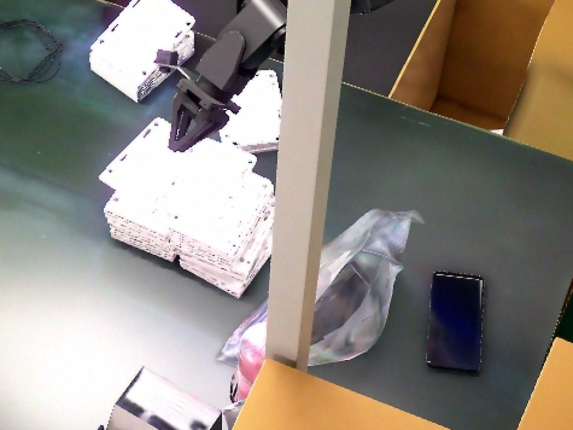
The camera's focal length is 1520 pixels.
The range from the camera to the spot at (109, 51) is 244 cm.
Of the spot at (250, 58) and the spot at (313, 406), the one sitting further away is the spot at (250, 58).
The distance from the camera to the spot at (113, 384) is 218 cm.
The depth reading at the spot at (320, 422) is 166 cm.
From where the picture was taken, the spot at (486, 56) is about 325 cm away.
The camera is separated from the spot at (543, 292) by 229 cm.
